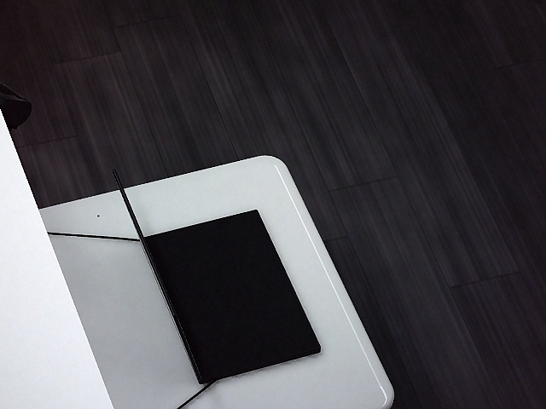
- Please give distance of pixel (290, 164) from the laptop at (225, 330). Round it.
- Around 135cm.
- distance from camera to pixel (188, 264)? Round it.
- Roughly 460cm from the viewpoint.
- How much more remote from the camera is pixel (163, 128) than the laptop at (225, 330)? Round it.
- Close to 134cm.
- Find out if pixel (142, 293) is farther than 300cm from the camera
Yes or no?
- yes
